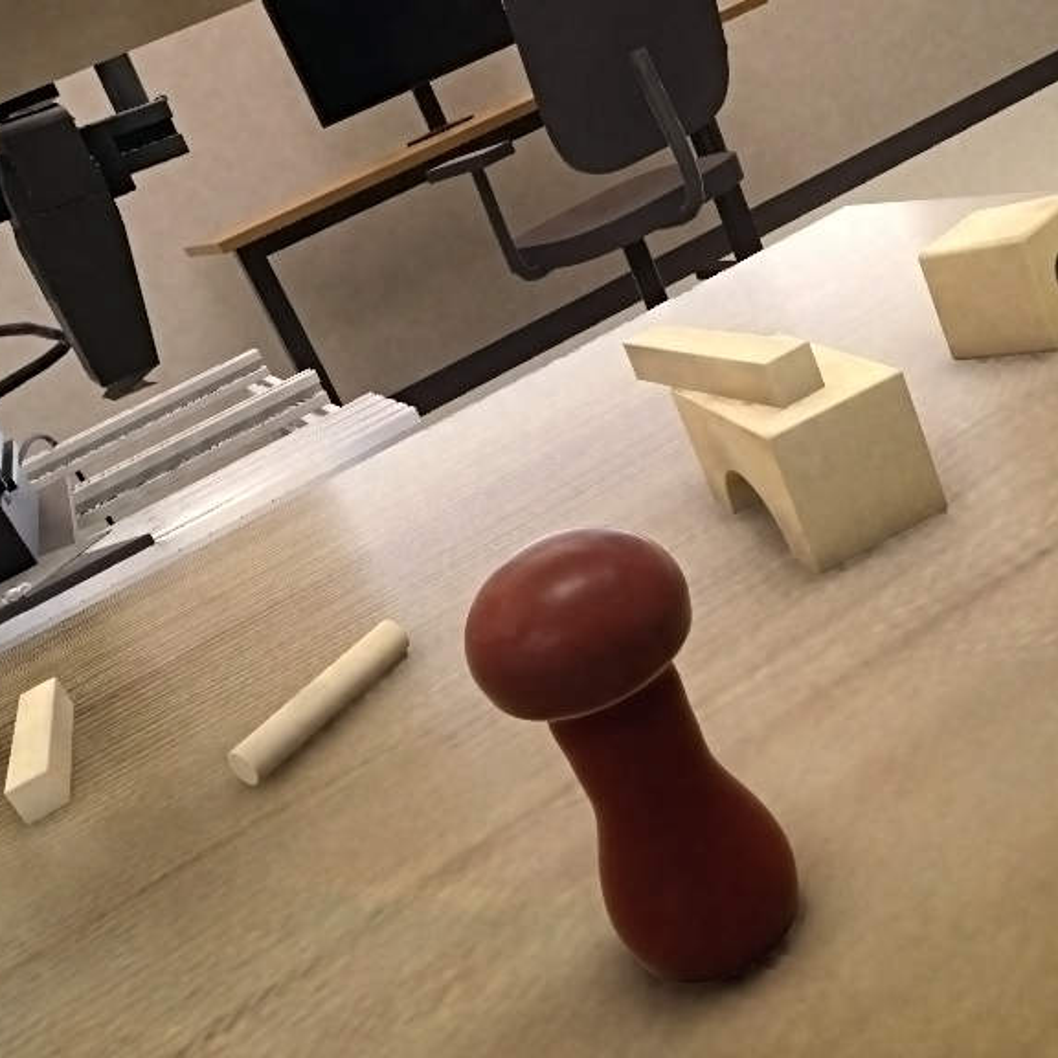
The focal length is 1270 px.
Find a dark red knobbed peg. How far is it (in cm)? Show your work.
Location: (619, 713)
Opposite edges: (535, 540), (749, 967)
Size in the image = √((749 − 535)² + (967 − 540)²) = 478 px
Real size ≈ 5.9 cm
Distance = focal length × real size / size in the image = 1270 × 5.9 / 478 = 15.7 cm
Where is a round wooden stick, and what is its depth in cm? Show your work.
Location: (248, 755)
Opposite edges: (236, 775), (401, 626)
Size in the image = √((401 − 236)² + (775 − 626)²) = 222 px
Real size ≈ 4.9 cm
Distance = focal length × real size / size in the image = 1270 × 4.9 / 222 = 28.0 cm
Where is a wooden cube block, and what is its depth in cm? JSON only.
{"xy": [1025, 274], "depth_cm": 29.2}
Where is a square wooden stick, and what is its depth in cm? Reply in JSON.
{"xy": [704, 370], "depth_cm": 26.7}
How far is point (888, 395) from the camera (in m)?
0.238
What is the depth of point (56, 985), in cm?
22.2
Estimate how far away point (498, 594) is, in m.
0.145
